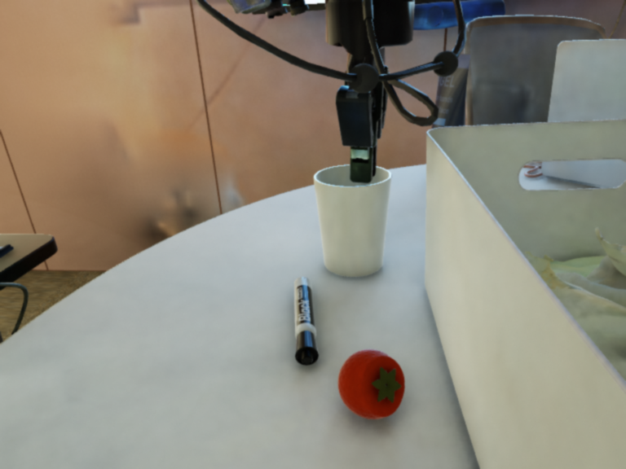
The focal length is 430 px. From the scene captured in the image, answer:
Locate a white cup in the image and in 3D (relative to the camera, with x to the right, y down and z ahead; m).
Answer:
(361, 227), at (0.050, -0.007, 0.445)

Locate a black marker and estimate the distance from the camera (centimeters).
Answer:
(306,324), 37.1 centimeters

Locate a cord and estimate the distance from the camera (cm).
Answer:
[24, 288], 48.3 cm

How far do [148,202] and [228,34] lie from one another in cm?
78.3

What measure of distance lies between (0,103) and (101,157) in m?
0.447

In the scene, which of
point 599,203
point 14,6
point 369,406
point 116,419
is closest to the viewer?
point 369,406

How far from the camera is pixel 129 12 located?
5.193 feet

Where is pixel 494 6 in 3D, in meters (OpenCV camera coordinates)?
(0.563, -0.710, 1.348)

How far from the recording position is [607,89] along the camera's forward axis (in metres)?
0.629

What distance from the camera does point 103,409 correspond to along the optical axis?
0.320 m

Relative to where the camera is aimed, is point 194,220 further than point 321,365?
Yes

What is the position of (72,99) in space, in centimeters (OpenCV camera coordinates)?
(-96.2, -54.1, 174.1)

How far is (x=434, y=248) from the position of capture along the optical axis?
0.375m

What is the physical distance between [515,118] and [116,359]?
1157 millimetres

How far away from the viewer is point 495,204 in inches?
17.14

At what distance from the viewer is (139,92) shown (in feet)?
5.576

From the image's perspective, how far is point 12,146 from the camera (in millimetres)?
1855

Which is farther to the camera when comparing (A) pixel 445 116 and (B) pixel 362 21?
(A) pixel 445 116

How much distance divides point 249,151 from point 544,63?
3.481ft

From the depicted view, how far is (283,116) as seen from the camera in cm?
167.9
